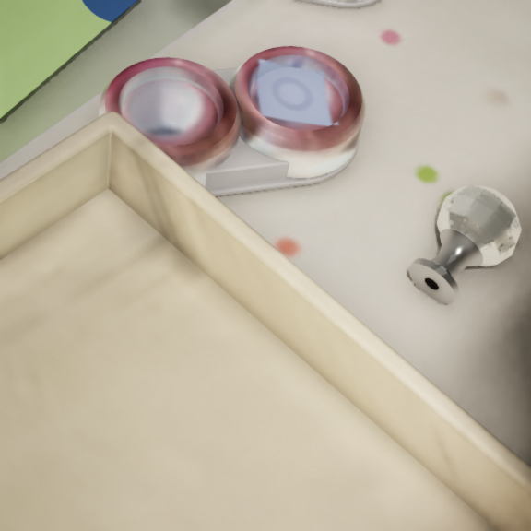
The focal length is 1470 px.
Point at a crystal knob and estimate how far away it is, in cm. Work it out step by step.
Location: (468, 234)
Edges: (439, 302), (496, 190)
Apparent size = √((496 - 439)² + (302 - 190)²) = 126 px
True size ≈ 2.6 cm
Depth = focal length × true size / apparent size = 1470 × 2.6 / 126 = 30.3 cm
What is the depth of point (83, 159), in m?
0.297
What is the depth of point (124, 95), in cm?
31.9
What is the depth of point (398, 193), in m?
0.331
